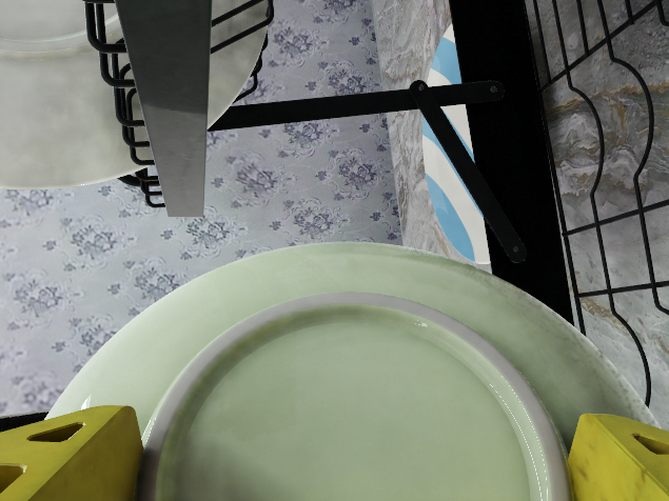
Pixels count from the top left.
The spot at (115, 489) or the spot at (20, 195): which one is nearer the camera?
1. the spot at (115, 489)
2. the spot at (20, 195)
-> 1
Estimate depth: the black dish rack at (516, 167).
1. 101 centimeters
2. 36 centimeters
3. 60 centimeters
-> 2
Need to know if the spot at (445, 337) is further from the camera than the spot at (97, 259).
1. No
2. Yes
-> 1
